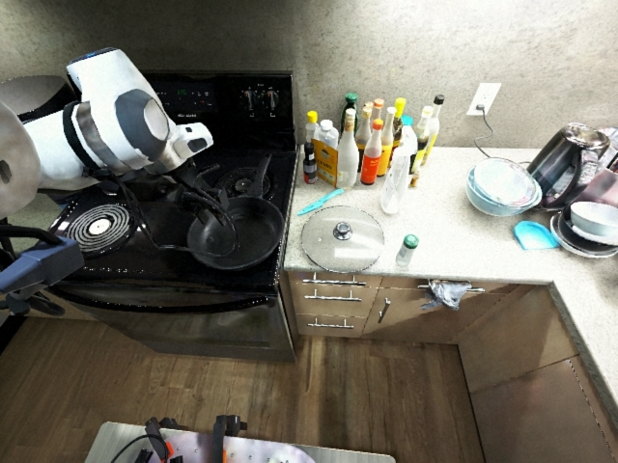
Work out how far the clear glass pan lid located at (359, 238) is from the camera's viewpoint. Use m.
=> Looks like 0.87m.
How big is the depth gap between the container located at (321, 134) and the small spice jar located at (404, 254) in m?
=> Approximately 0.16m.
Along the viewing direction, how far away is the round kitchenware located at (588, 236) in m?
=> The round kitchenware located at (588, 236) sits about 0.78m away.
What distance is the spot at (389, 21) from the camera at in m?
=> Roughly 0.85m.
